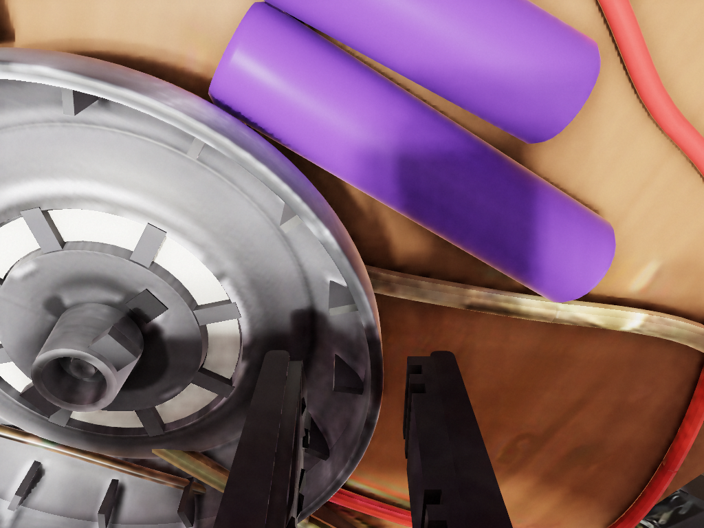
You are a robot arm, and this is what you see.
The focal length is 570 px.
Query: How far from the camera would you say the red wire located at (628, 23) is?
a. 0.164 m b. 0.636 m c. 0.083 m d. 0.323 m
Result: c
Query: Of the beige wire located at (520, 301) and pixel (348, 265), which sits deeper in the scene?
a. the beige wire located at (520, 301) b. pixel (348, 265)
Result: a
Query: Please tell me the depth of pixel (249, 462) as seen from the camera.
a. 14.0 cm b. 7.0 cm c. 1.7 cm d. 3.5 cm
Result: b
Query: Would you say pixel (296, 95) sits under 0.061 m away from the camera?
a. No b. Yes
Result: a
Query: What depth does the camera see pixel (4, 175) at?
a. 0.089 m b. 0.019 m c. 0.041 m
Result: a
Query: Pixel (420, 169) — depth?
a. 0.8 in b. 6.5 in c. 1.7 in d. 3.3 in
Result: d
